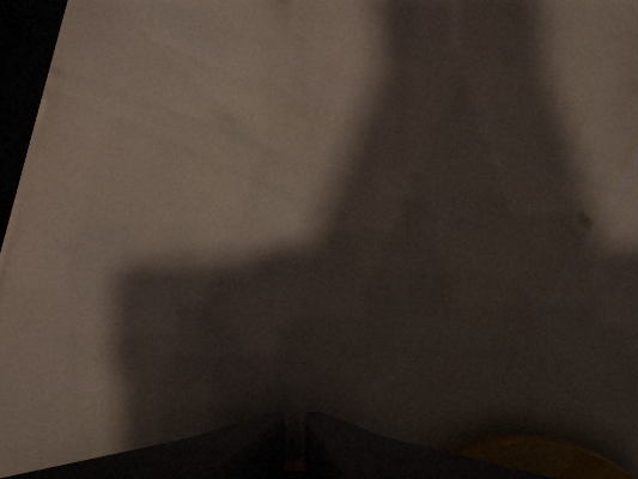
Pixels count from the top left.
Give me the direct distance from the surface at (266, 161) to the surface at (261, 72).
~1.5 centimetres.
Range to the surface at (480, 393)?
~8.5 centimetres.
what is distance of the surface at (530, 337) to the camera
~8.5 centimetres.
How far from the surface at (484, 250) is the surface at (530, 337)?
~1.7 centimetres.
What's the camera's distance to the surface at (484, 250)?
~8.4 centimetres.
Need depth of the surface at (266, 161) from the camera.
~8.3 centimetres.
